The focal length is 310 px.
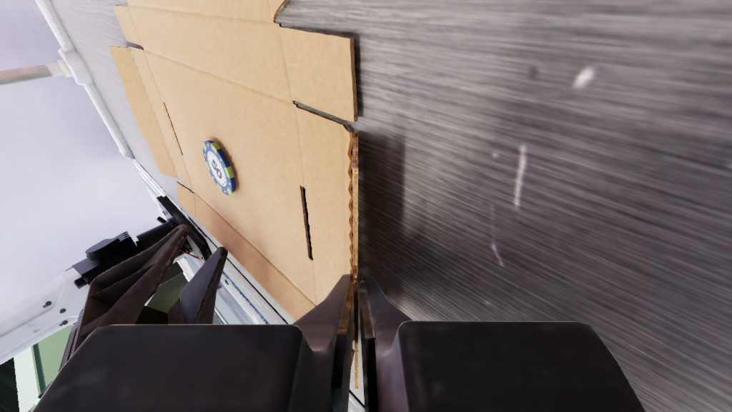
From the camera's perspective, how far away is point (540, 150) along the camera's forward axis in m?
0.070

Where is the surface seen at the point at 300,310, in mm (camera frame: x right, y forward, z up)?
(-45, 218, -72)

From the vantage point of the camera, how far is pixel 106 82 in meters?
0.457

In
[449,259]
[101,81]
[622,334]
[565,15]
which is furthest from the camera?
[101,81]

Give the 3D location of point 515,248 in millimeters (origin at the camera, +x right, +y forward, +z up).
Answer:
(41, 87, -12)

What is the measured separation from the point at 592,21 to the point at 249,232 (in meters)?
0.235

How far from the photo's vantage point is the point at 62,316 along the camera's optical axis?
1.353 feet

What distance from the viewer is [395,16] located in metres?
0.080

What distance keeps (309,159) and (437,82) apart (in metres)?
0.073

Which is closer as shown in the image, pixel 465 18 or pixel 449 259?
pixel 465 18

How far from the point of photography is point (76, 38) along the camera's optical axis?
467mm

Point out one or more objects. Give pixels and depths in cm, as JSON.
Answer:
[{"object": "clothes rack", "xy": [16, 75], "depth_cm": 48.1}, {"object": "brown cardboard box", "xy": [199, 73], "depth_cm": 18.6}]

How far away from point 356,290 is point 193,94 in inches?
7.10

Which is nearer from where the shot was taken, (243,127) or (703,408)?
(703,408)

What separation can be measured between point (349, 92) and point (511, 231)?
0.208 feet

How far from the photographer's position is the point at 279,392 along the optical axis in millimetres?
28

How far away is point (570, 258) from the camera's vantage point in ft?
0.253

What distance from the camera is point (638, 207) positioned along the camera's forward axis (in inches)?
2.44
